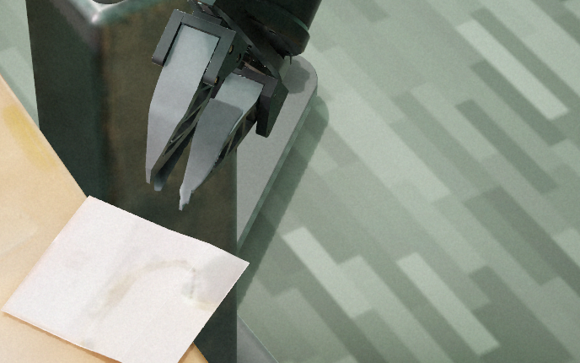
Q1. I want to know how far the spot at pixel <77, 101> is from the camera. Give it in meters.
A1. 1.34 m

Q2. Does the spot at pixel <72, 102> lie farther from the camera than the spot at pixel <88, 214>?
A2. yep

Q3. What distance separates the spot at pixel <118, 139> from the camera, in meters?
A3. 1.33 m

Q4. What is the distance between the camera and the spot at pixel <88, 76>, in meters?
A4. 1.30 m

Q5. What depth does the camera see the spot at pixel <110, 148> at, in meters?
A5. 1.34 m

